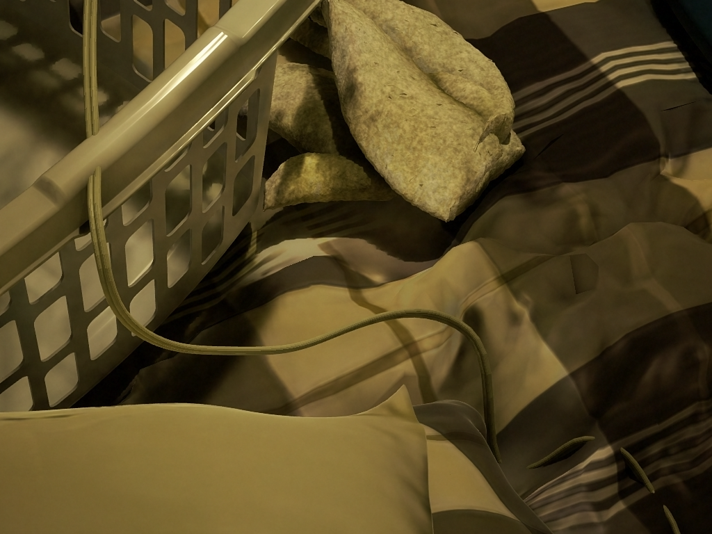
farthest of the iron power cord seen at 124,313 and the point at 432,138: The point at 432,138
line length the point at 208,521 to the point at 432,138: 42.9 centimetres
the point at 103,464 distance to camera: 66.9 centimetres
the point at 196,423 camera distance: 72.7 centimetres
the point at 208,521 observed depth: 64.1 centimetres
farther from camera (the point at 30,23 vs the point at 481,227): The point at 30,23
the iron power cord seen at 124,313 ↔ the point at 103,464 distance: 9.8 centimetres
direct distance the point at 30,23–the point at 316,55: 20.8 centimetres
